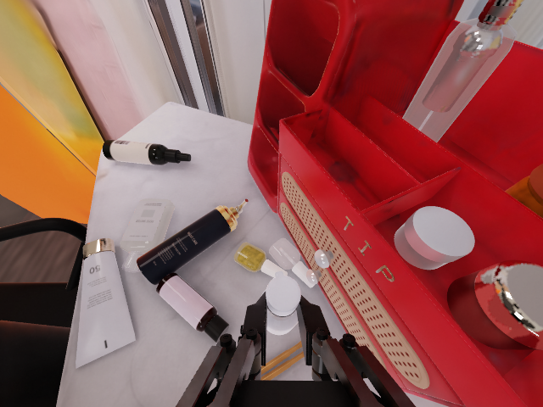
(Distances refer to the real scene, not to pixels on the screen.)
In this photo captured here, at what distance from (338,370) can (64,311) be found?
743 millimetres

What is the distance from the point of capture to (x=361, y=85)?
0.19 metres

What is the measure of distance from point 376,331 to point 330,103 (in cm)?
19.2

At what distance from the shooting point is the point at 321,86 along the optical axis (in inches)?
7.40

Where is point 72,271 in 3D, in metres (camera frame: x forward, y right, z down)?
(0.554, -0.520, 0.178)

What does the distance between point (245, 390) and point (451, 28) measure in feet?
1.00

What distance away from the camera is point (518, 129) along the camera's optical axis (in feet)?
0.57

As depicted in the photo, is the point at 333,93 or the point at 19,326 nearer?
the point at 333,93

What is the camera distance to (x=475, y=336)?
0.12 meters

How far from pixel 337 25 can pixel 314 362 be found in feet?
0.86

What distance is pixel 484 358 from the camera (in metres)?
0.09

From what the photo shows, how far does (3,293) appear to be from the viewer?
1.850 feet

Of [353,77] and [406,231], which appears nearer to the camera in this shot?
[406,231]

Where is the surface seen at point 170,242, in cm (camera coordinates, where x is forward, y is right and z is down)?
(27.5, -13.0, 5.0)

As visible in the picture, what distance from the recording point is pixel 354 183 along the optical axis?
190 mm

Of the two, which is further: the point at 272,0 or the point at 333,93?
the point at 272,0

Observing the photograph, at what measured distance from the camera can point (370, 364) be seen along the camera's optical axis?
8.7cm
